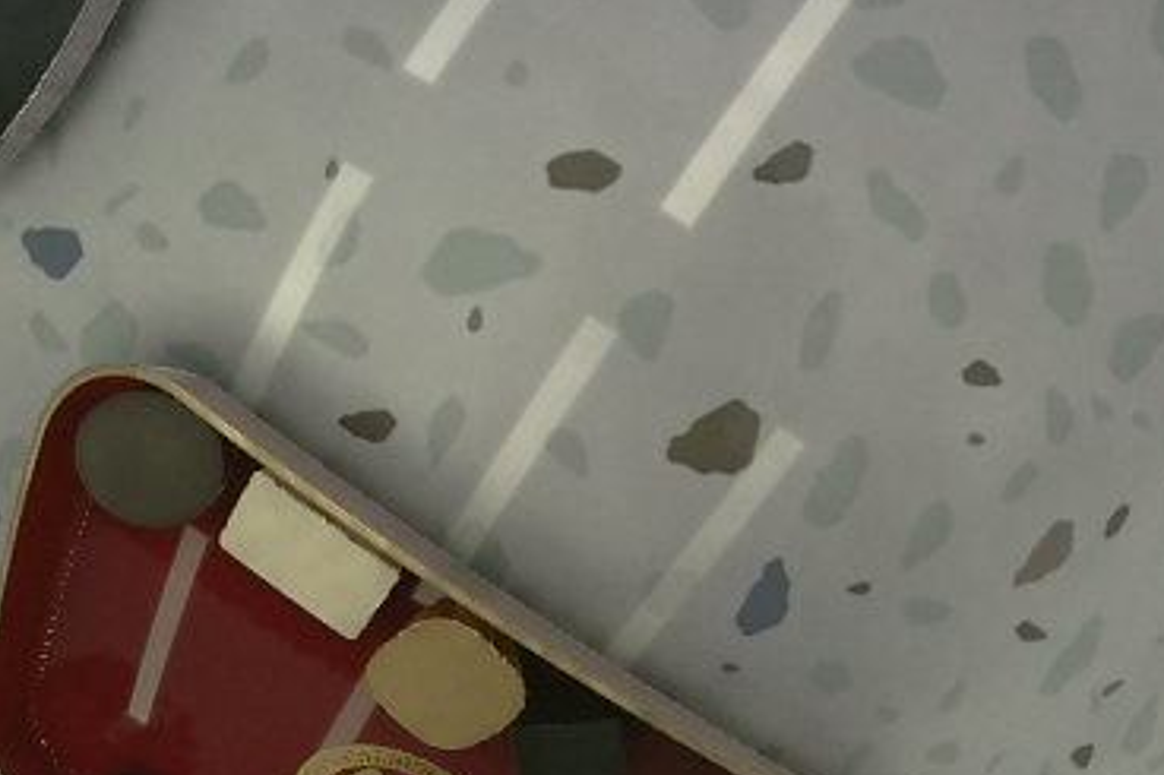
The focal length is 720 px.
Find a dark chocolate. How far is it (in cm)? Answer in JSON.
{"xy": [548, 738], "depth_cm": 14.4}
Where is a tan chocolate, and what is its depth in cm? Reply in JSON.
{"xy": [463, 691], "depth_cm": 13.3}
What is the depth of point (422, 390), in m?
0.137
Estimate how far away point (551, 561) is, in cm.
15.0
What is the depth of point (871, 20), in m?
0.111
